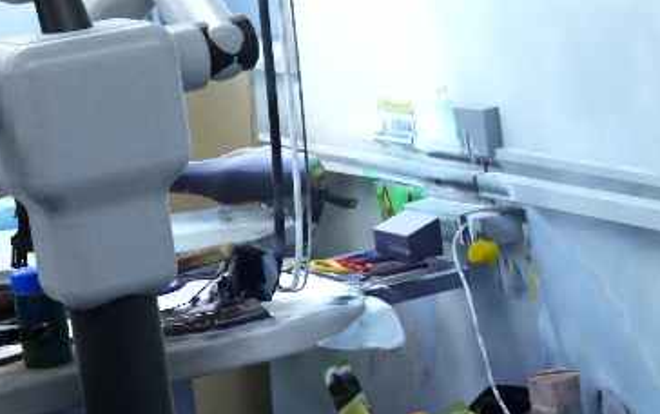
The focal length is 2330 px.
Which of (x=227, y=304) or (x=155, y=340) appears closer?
(x=155, y=340)

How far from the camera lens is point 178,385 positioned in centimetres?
387.7

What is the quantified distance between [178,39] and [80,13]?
0.486 ft

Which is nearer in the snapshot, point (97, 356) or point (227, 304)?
point (97, 356)

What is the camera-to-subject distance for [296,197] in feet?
12.40

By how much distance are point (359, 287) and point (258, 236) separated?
37.9 centimetres

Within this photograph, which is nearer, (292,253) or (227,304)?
(227,304)

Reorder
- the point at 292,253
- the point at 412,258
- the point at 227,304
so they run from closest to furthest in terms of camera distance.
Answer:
1. the point at 227,304
2. the point at 412,258
3. the point at 292,253

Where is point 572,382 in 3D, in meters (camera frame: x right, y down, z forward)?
(0.385, 0.279, 3.735)

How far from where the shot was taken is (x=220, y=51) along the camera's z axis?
3.35m

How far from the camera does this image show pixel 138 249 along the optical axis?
3.28 meters

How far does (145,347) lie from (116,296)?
88mm

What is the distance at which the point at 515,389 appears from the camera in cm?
382.7

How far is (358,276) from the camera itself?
392.0 centimetres

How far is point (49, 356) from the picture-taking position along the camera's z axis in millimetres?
3567

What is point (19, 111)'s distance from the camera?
317.1cm

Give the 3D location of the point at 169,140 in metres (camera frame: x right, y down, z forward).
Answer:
(-0.224, -0.093, 3.253)

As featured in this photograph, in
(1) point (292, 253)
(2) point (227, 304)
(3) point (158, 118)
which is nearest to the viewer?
(3) point (158, 118)

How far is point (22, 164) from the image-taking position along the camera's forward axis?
10.461 ft

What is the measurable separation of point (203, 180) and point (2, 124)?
102.0cm

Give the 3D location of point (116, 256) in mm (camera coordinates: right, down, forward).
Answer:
(-299, 70, 3265)

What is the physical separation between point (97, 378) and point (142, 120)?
1.245 feet

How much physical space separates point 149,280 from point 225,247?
1.400 feet
